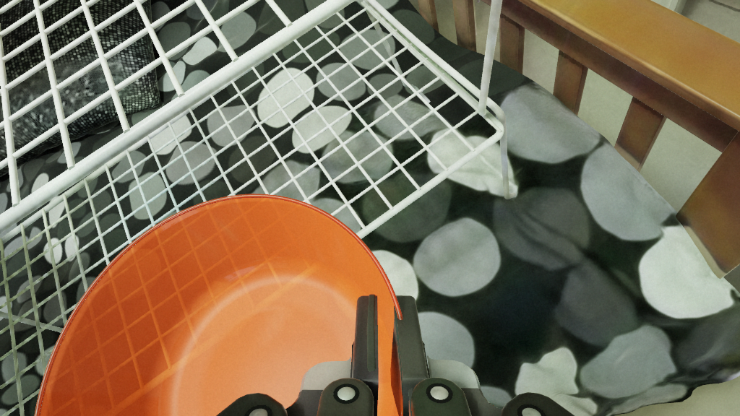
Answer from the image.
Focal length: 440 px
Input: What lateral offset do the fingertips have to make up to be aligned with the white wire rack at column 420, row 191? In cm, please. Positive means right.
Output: 3.5
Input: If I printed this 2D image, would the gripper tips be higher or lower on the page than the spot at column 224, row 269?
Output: lower
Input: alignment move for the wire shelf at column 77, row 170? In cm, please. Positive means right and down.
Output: [-12.5, -3.4]
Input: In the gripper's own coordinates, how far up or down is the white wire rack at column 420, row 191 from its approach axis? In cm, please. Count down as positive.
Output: 3.4
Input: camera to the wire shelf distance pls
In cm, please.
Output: 18.1
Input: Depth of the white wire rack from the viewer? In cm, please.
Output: 35.1
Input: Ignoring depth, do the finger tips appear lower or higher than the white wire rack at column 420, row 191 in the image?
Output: lower
